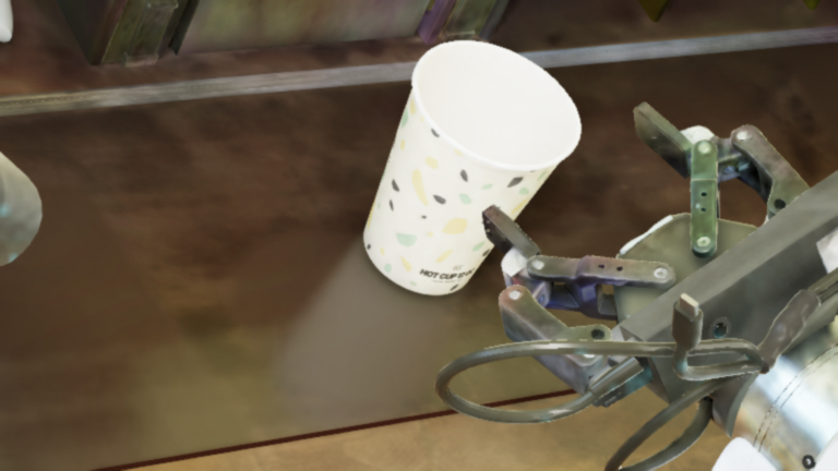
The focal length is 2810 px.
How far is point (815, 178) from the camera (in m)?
1.619
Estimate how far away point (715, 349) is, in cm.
111.8
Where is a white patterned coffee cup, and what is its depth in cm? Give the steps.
Pixel: (469, 99)
Endpoints: (371, 260), (531, 61)
Size in the image = √((531 − 371)² + (260 − 61)²) = 255 px
True size ≈ 13.0 cm
Depth = focal length × true size ÷ size in the image = 2810 × 13.0 ÷ 255 = 143.3 cm
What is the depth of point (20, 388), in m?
1.299
